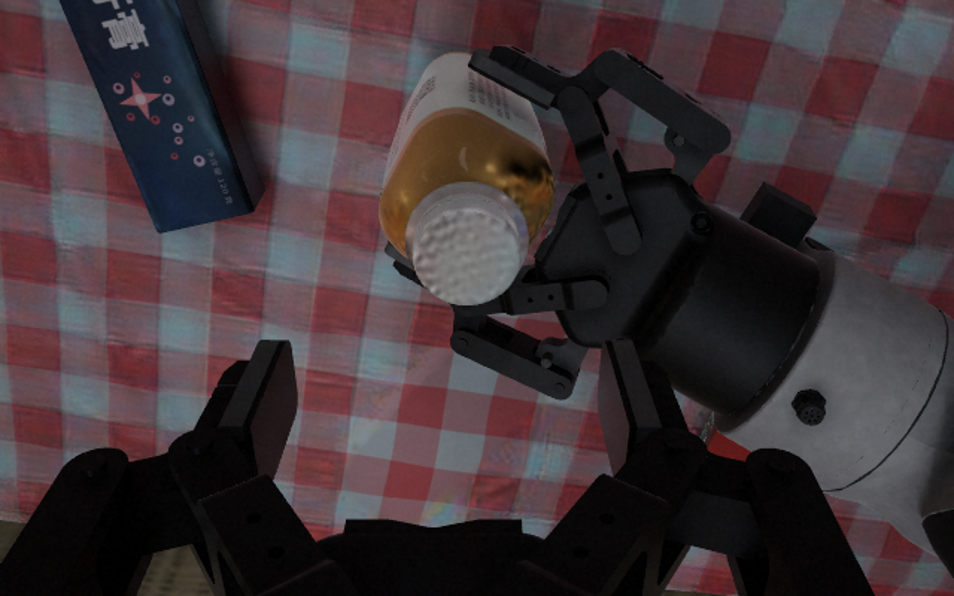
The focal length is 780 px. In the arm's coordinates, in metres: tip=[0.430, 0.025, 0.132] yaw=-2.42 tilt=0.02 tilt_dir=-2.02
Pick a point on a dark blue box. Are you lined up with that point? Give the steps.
Dark blue box: pixel (157, 122)
Going straight down, the gripper lands at: (450, 264)
Offset right in the image ≈ -0.145 m
Offset up in the image ≈ 0.006 m
Image right, in the arm's axes = (cos(yaw), sin(yaw)) = (cos(-2.42), sin(-2.42)) = (-0.751, -0.661)
Image up, in the arm's axes = (-sin(yaw), cos(yaw)) = (0.661, -0.751)
Move = offset right * image right + offset up * image up = -0.145 * (-0.751, -0.661) + 0.006 * (0.661, -0.751) = (0.113, 0.091) m
Goal = tip + move = (0.430, 0.025) + (0.113, 0.091) = (0.543, 0.116) m
Length of the move = sqrt(0.113^2 + 0.091^2) = 0.145 m
Lined up (within 0.02 m)? 0.145 >= 0.02, so no
